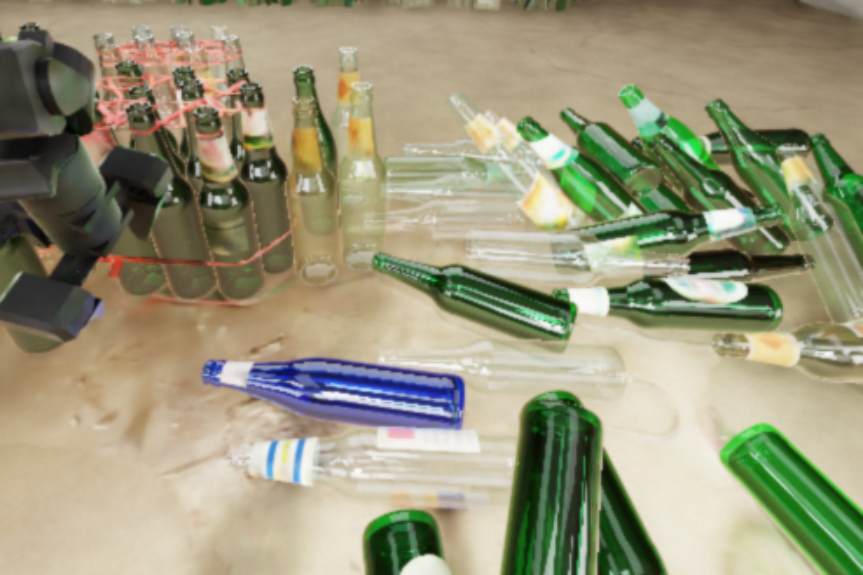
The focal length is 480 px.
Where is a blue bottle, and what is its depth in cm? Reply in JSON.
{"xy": [341, 388], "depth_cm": 46.7}
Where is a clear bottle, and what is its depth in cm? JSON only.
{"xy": [350, 462], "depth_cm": 40.8}
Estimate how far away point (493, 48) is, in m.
1.64
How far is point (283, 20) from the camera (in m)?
1.89
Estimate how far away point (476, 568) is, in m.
0.40
